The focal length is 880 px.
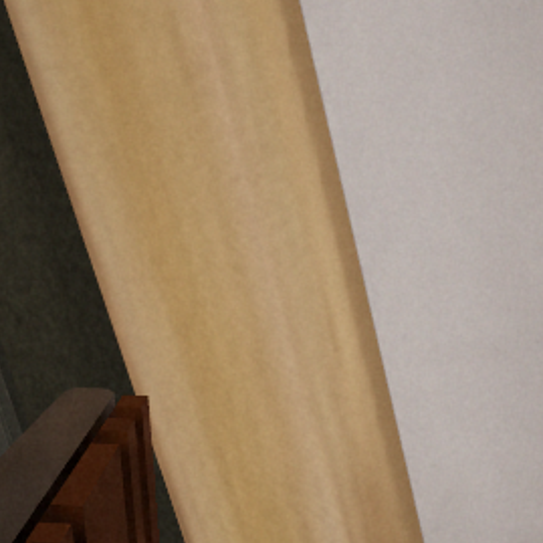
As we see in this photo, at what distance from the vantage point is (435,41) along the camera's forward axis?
22.7cm

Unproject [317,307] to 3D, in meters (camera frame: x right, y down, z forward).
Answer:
(0.015, 0.012, 0.274)

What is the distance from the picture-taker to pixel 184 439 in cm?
30.2

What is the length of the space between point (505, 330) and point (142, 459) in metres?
0.19

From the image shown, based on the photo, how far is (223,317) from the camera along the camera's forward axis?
0.28 metres

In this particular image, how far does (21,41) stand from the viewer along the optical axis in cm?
27.8

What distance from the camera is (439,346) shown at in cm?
24.8

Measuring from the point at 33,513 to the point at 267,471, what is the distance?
24.9cm

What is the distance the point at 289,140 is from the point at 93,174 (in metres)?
0.06

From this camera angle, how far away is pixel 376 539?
11.47 inches

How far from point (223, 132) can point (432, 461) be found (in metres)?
0.12

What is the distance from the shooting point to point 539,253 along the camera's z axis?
9.15 inches

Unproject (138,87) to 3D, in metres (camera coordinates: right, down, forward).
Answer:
(-0.039, -0.053, 0.272)

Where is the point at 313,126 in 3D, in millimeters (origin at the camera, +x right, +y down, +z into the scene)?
(12, -41, 259)

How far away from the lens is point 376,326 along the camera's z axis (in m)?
0.25

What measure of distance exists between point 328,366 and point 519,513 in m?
0.07

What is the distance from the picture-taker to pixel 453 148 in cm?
23.2
